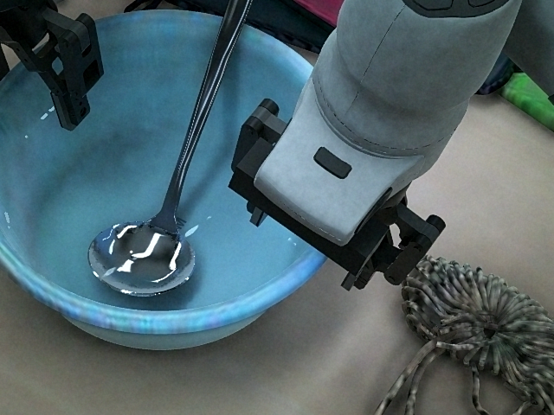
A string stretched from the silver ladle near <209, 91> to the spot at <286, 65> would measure 0.06 m.
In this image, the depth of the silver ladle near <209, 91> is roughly 1.43 m.
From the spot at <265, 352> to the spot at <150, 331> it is 0.12 m.
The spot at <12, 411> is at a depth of 1.37 m.
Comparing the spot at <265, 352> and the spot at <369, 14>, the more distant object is the spot at <265, 352>.
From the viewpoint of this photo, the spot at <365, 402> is 1.38 m away.
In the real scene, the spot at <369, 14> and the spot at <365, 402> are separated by 0.38 m, point to point.
